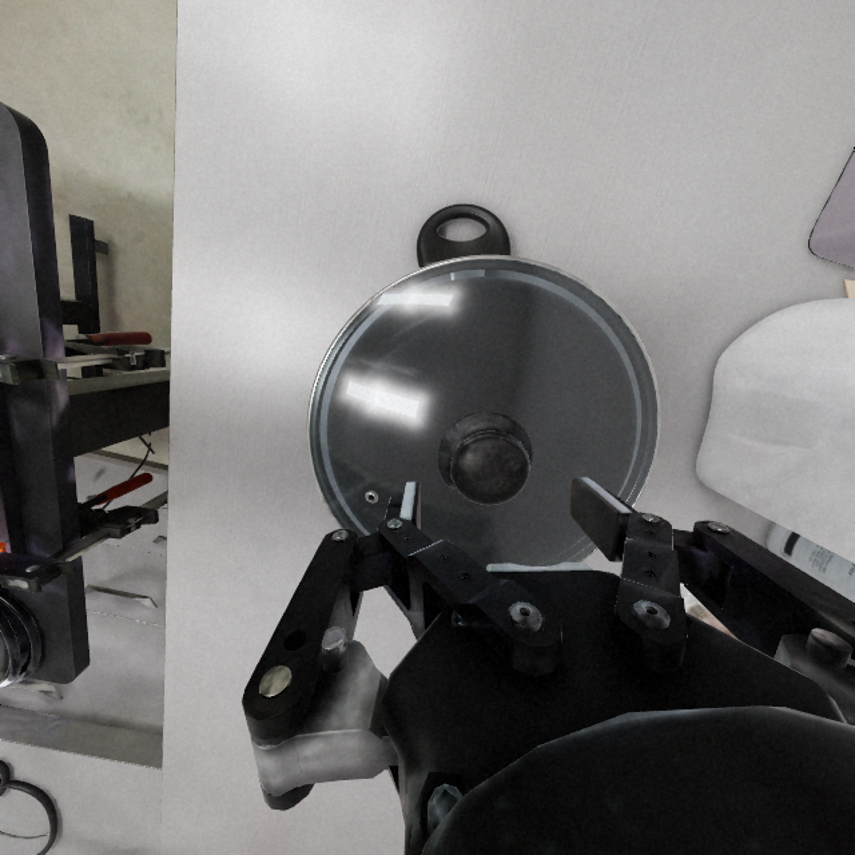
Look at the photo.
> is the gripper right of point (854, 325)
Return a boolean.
False
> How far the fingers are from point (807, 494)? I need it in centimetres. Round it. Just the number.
26
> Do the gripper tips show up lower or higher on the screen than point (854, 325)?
Lower
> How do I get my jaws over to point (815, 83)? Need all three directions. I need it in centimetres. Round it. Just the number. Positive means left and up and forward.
[-27, +28, +16]
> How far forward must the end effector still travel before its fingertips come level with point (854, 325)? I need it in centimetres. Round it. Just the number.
8
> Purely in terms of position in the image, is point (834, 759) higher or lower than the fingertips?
Lower
